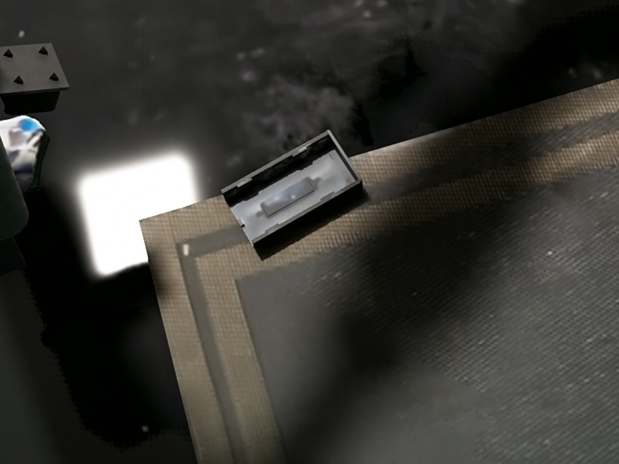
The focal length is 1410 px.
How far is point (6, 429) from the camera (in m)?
0.675
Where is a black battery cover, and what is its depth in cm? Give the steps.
Location: (263, 205)
Edges: (237, 220), (348, 158)
Size in pixels = sqrt((348 - 237)**2 + (220 - 158)**2) = 127 px
Real size ~ 6.4 cm
Depth = focal length * real size / size in pixels = 1410 * 6.4 / 127 = 71.1 cm
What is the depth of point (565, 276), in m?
0.690
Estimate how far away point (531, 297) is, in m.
0.686
